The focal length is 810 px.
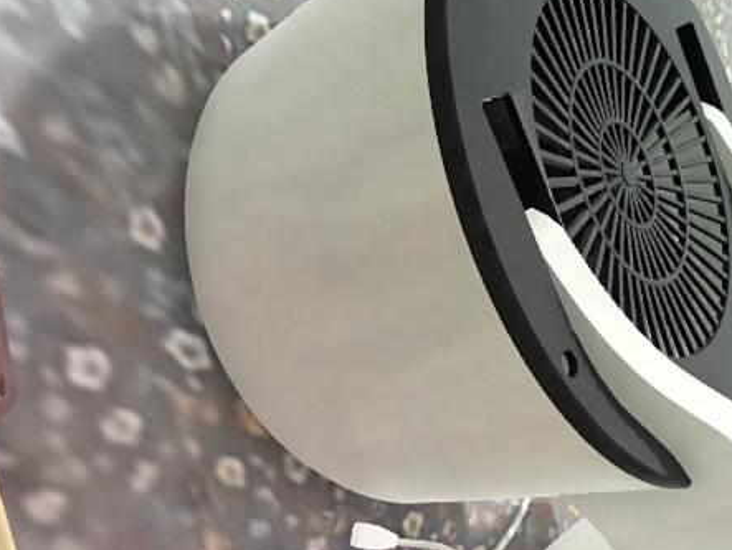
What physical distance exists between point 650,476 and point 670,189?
0.114 m

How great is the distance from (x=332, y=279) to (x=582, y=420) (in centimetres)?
7.6

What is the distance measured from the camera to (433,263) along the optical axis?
19.8 centimetres

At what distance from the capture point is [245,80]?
0.267 metres

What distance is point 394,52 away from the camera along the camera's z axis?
0.675 feet

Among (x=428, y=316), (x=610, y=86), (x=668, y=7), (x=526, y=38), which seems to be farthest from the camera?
(x=668, y=7)

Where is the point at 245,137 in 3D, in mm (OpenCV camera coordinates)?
(-36, -41, 250)

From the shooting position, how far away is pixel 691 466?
225 millimetres

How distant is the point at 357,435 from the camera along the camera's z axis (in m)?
0.248

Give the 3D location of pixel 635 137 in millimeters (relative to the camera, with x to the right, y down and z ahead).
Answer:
(91, -46, 276)

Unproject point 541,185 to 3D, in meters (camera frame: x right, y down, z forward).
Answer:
(0.046, -0.023, 0.214)

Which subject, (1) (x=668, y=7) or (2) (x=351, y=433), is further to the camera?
(1) (x=668, y=7)

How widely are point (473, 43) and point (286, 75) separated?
2.53 inches

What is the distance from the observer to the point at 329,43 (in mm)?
230

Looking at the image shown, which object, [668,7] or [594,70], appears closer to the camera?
[594,70]

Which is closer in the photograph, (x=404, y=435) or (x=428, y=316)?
(x=428, y=316)

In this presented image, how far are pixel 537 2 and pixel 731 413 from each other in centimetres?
12.8

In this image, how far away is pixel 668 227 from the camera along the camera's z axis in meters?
0.279

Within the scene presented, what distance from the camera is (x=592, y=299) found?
0.204 metres

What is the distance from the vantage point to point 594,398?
201 mm

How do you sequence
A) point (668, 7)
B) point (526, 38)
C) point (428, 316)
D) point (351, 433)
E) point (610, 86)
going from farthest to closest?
point (668, 7), point (610, 86), point (351, 433), point (526, 38), point (428, 316)

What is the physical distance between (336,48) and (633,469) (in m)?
0.139

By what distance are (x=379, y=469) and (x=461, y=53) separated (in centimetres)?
13.4
